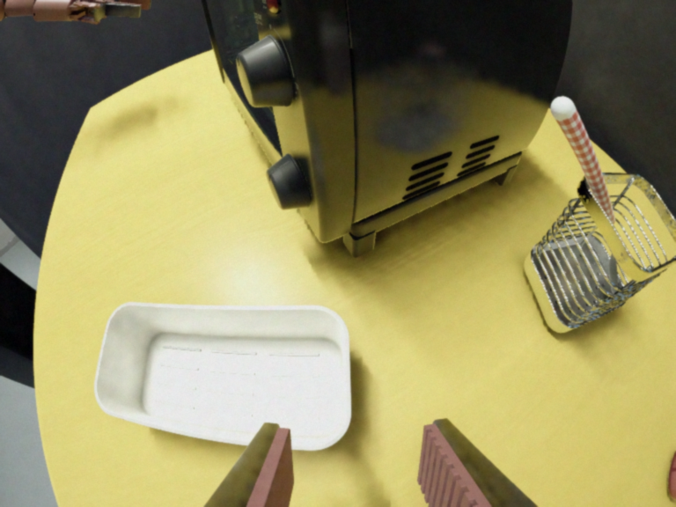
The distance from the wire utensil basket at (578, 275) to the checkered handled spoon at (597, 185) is 109 millimeters.
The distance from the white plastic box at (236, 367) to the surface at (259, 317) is 50 millimeters.
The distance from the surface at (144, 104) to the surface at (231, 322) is 528 millimeters.
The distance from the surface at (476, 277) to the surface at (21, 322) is 623 millimeters.
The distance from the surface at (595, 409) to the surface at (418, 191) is 224 millimeters.
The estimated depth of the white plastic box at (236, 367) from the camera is 180 millimeters.
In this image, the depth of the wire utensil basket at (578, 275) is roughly 194 millimeters.
